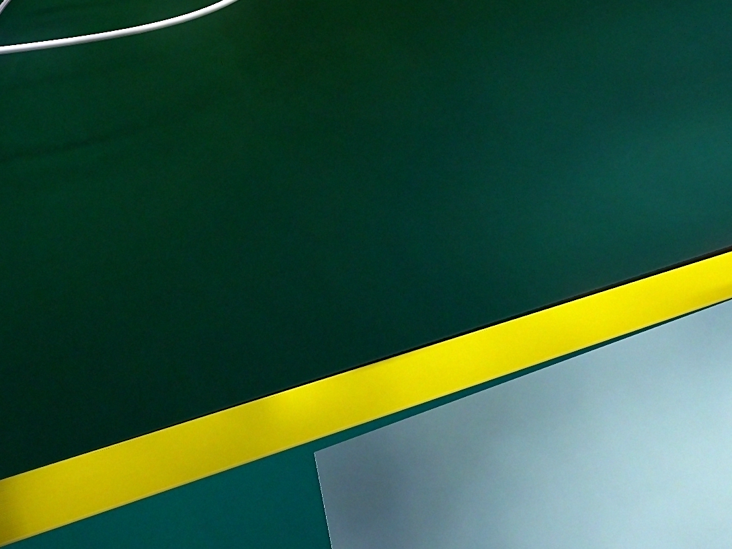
- So how far away from us is pixel <579, 226> in this picture, in mm? Answer in JSON.
- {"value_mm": 583}
- What depth does the camera see pixel <270, 163> at, in mm? Answer in JSON.
- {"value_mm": 581}
- Which is the far one, pixel <351, 455> or pixel <255, 225>? Answer in JSON.
- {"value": "pixel <255, 225>"}
- Which of these is closer to the viewer: pixel <659, 177> or pixel <297, 298>? Answer in JSON.
- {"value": "pixel <297, 298>"}
- Is pixel <276, 140> more than 1000 millimeters from where the picture was taken? Answer in JSON.
- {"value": false}
- need distance pixel <297, 298> to pixel <270, 163>
Report lengths in mm. Answer in JSON.
- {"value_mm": 105}
- Can you estimate how far pixel <351, 455> is from pixel <276, 140>, in mm? Answer in JSON.
- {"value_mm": 228}
